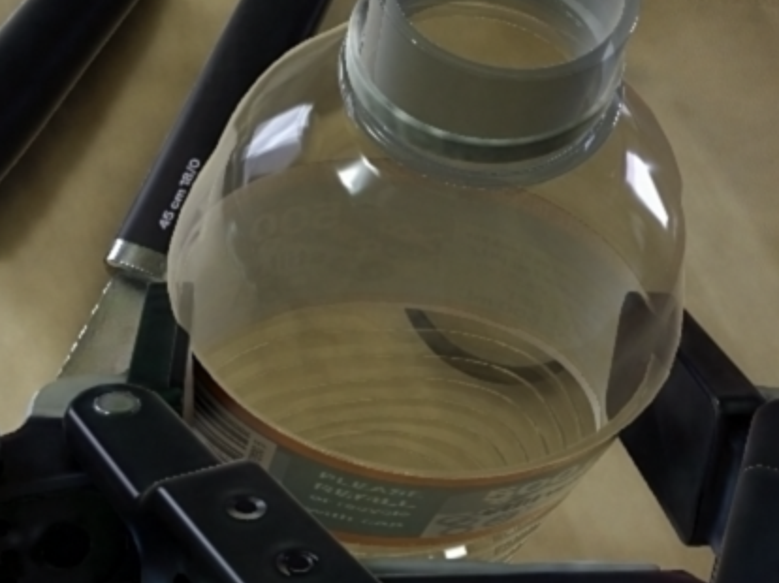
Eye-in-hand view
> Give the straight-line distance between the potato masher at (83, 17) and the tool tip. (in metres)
0.219
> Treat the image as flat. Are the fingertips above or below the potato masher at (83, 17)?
below
